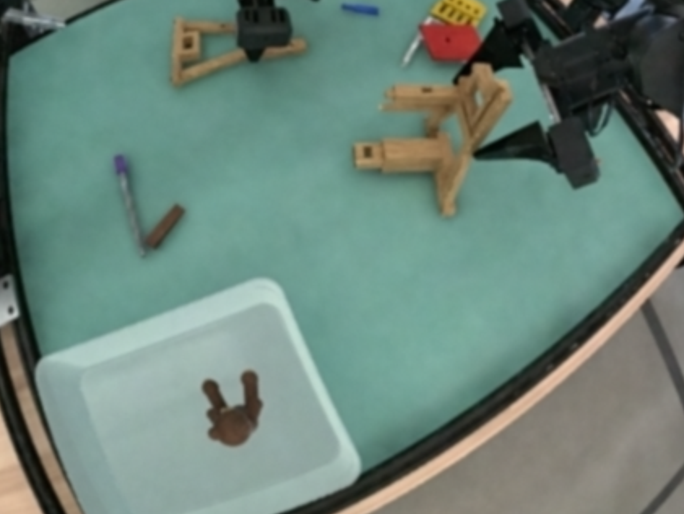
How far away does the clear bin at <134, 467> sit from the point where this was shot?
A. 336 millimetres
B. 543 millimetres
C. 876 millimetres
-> A.
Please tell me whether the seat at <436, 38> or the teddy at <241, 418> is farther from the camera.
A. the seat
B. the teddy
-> A.
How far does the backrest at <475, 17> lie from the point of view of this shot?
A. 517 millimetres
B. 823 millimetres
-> A.
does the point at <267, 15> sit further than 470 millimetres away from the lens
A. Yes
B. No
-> B.
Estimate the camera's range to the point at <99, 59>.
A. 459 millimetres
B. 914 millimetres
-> A.
